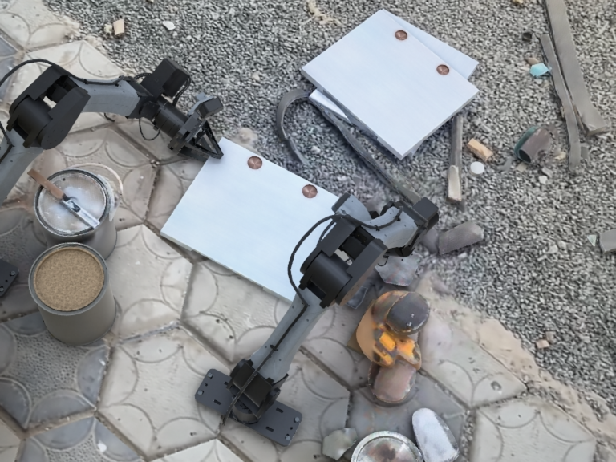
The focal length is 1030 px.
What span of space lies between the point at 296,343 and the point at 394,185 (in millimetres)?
545

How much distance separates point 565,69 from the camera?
2.330 metres

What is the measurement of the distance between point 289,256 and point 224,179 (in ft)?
0.701

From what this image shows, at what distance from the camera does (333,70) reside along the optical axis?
88.82 inches

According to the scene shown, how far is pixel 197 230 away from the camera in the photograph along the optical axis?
206.3 centimetres

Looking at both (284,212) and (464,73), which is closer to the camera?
(284,212)

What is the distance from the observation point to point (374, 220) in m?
1.765

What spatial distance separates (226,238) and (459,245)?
480 mm

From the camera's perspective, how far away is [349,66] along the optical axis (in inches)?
89.11

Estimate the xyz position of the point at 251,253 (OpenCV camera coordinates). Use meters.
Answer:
(-0.114, 0.044, 2.058)

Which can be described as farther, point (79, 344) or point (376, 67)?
point (376, 67)

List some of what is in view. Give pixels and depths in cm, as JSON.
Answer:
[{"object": "white elongated block", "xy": [435, 439], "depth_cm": 191.5}, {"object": "white panel", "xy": [393, 59], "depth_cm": 228.1}, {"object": "paint can", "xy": [101, 236], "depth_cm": 194.9}]

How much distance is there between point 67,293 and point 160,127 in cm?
44.1

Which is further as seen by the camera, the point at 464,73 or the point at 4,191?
the point at 464,73

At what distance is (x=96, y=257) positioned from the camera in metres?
1.875

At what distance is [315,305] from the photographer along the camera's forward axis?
67.47 inches

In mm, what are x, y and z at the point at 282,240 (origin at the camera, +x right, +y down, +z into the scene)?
(-51, 19, 2078)

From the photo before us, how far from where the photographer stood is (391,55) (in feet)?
7.501
